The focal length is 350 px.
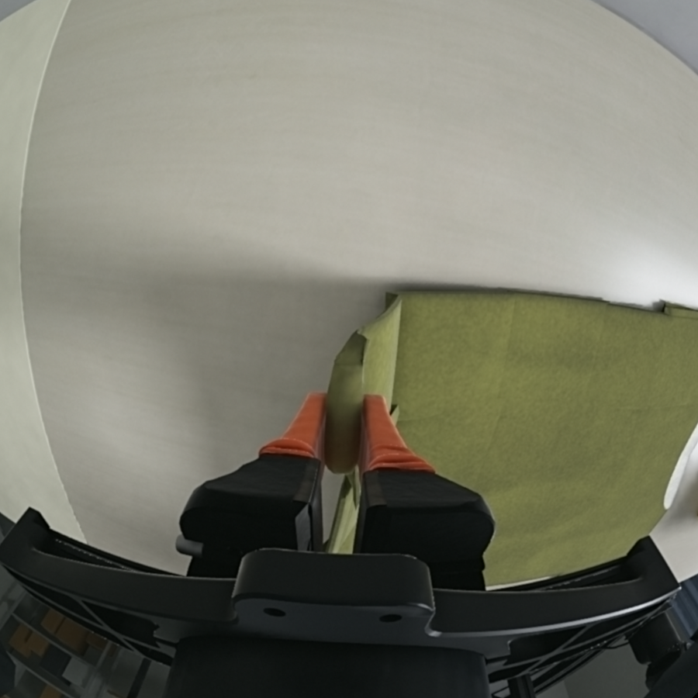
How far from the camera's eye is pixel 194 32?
0.143 m

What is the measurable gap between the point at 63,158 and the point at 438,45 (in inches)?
10.81

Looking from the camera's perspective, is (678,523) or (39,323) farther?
(678,523)

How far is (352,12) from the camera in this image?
141 millimetres

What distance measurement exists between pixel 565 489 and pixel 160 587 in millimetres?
312

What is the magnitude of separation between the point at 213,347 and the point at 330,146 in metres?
0.144

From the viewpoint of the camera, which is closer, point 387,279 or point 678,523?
point 387,279

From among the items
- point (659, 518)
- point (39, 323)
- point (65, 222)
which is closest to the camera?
point (65, 222)

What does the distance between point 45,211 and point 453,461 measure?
1.204 feet

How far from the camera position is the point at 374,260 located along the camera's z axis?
0.195 metres

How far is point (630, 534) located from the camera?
10.80 inches

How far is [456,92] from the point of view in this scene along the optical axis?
0.521ft

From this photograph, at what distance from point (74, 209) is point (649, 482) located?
1.878 ft

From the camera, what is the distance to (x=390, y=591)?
0.028 meters

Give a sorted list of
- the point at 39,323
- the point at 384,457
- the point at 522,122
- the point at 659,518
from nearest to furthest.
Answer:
the point at 384,457 → the point at 522,122 → the point at 39,323 → the point at 659,518

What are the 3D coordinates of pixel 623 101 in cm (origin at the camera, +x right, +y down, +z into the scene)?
(20.0, -17.4, 14.7)

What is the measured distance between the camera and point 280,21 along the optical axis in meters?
0.143

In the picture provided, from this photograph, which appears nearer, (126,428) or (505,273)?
(505,273)

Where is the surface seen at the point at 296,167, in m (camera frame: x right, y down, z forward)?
(-0.029, -0.104, 0.177)

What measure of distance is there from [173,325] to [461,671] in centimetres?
23.1

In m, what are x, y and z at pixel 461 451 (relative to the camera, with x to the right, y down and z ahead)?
(0.079, 0.072, 0.228)

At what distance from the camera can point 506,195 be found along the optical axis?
178mm

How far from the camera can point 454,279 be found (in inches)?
7.74
